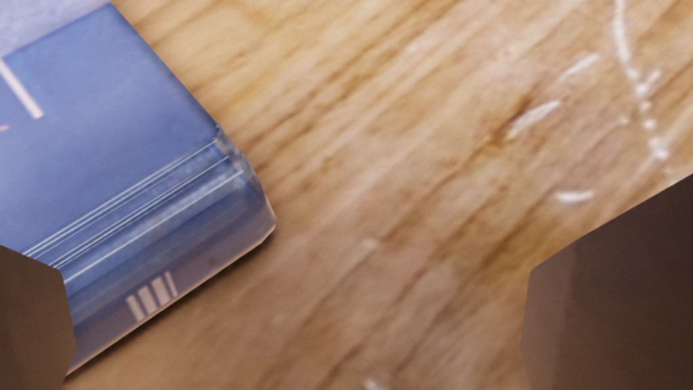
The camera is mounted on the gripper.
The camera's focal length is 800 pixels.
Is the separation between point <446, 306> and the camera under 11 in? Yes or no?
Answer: yes
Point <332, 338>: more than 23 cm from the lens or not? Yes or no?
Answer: no
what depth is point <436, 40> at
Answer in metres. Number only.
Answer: 0.170
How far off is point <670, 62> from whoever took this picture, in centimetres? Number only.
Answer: 16.9
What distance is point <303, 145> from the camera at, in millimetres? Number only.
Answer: 155
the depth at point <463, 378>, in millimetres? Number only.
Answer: 132
